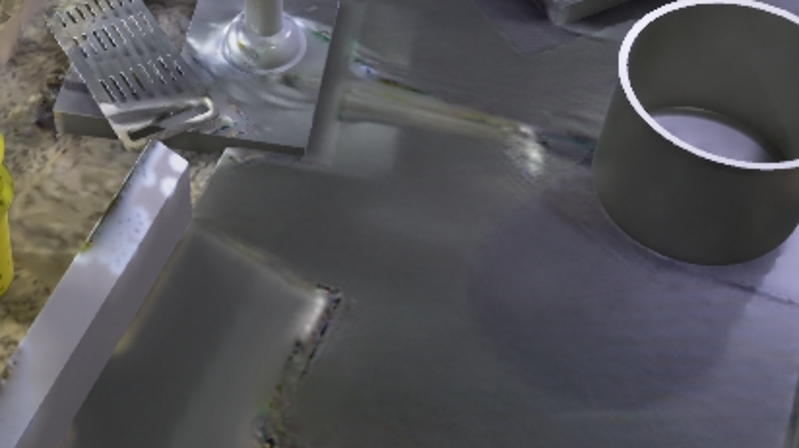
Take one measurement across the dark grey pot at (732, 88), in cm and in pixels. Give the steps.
Physical size ≈ 27.6 cm
Edges: (695, 263), (761, 2)
Size in pixels = √((761 - 695)² + (263 - 2)²) = 269 px
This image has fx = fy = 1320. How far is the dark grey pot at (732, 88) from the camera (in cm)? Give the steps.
Depth = focal length × physical size / size in pixels = 1320 × 27.6 / 269 = 135.4 cm
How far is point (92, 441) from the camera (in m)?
1.24
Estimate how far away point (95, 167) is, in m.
1.46
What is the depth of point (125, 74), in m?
1.49
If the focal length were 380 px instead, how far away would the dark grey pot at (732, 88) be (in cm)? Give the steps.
Depth = focal length × physical size / size in pixels = 380 × 27.6 / 269 = 39.0 cm
